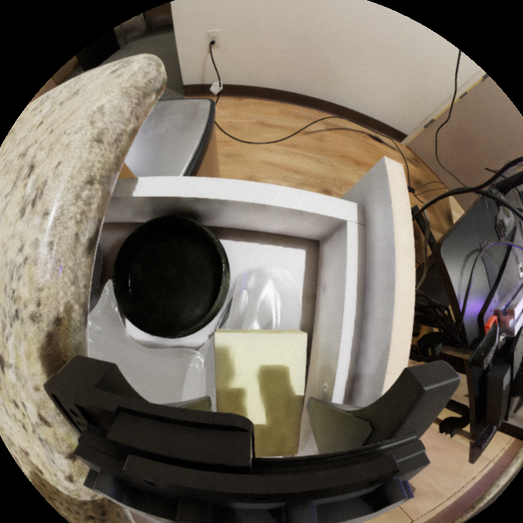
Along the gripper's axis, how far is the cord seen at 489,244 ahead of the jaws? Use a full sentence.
For the fingertips to be even with the cord seen at 489,244, the arm must advance 3.0 in.
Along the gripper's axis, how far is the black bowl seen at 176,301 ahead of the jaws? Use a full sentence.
For the fingertips to be even with the black bowl seen at 176,301, the arm must advance 1.8 in.
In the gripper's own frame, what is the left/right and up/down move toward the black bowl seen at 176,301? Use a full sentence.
Aligning the claw with the black bowl seen at 176,301 in the tool frame takes 2.6 in left and 2.5 in up.
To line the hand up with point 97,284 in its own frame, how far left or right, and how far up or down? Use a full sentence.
To center point 97,284 on the tool axis, the gripper moves 5.8 in left and 3.3 in up.
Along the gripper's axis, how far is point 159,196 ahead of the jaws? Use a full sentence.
For the fingertips to be even with point 159,196, the arm must advance 1.1 in.
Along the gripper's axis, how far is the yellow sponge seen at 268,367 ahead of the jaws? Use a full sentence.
For the fingertips to be even with the yellow sponge seen at 268,367, the arm must advance 0.5 in.
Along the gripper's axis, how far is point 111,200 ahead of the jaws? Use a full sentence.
For the fingertips to be even with point 111,200, the arm must advance 1.2 in.
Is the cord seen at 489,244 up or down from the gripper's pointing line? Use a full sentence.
For pointing at the cord seen at 489,244, the required vertical shift in the gripper frame is up.
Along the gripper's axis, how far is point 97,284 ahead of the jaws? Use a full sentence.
For the fingertips to be even with point 97,284, the arm must advance 1.7 in.
